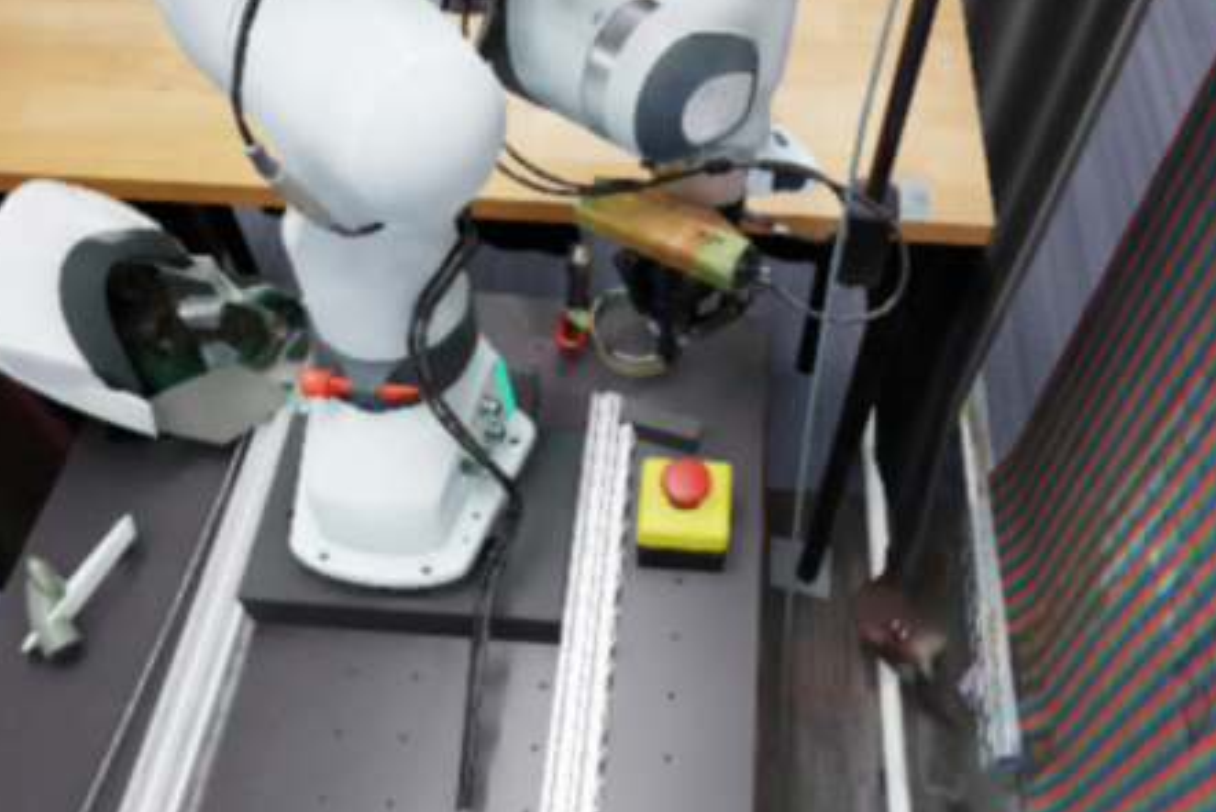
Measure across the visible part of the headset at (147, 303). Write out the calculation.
Actual size ≈ 16.6 cm
Edge pixels: (92, 415), (178, 242)
Size in pixels = sqrt((178 - 92)^2 + (415 - 242)^2) = 193 px
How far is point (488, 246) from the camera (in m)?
2.22
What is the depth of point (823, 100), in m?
1.14
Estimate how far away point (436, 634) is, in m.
0.81
